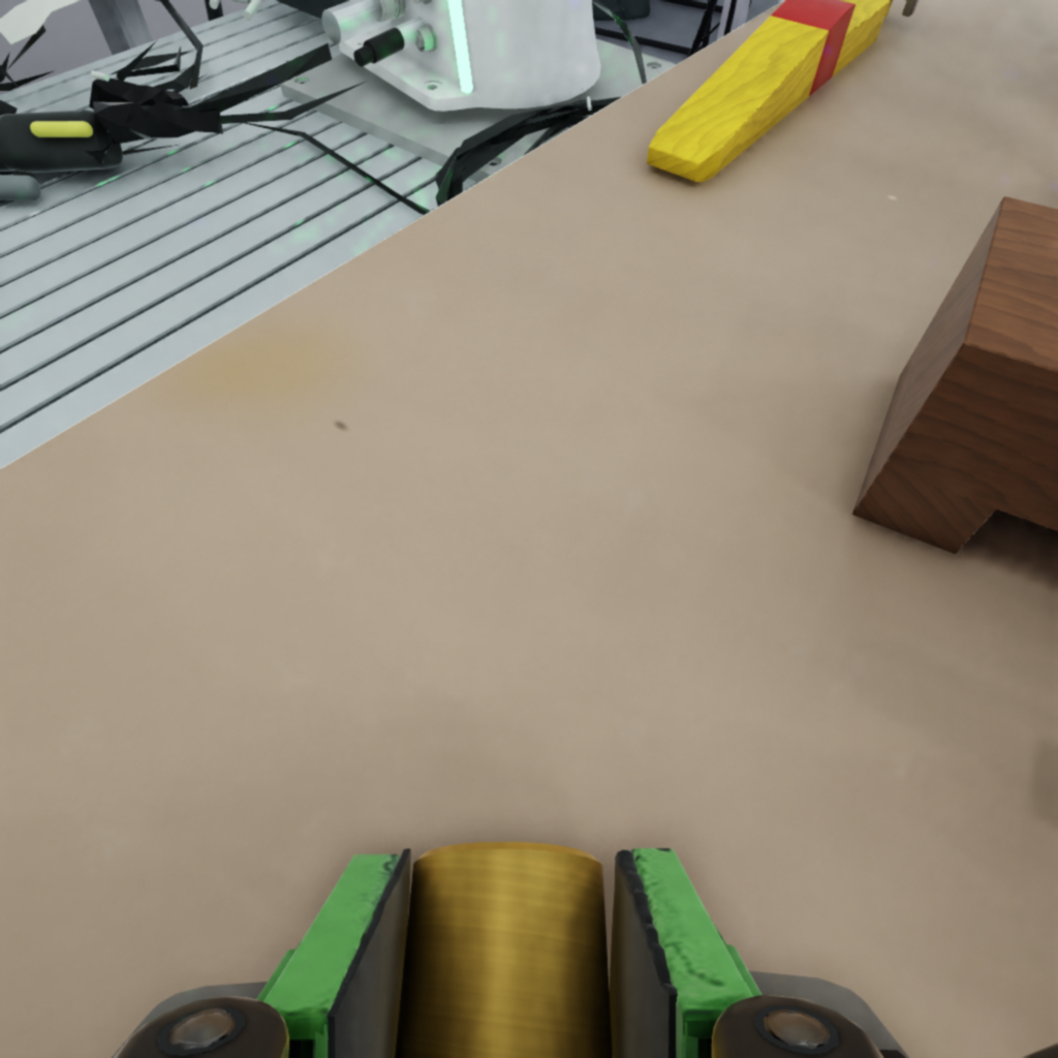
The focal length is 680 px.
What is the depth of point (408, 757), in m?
0.122
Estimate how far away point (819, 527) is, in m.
0.151
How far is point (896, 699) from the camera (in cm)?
12.8
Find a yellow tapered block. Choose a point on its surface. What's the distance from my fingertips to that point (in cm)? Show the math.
Where the fingertips would meet: pixel (507, 933), depth ≈ 9.3 cm
Yellow tapered block: pixel (790, 74), depth ≈ 24.6 cm
Ahead = object depth − fingertip depth = 24.6 − 9.3 = 15.3 cm
Right of the fingertips ≈ 9.7 cm
Down from the fingertips ≈ -21.9 cm
Total distance = √(ahead² + right² + down²) = √(15.3² + 9.7² + (-21.9)²) = 28.4 cm
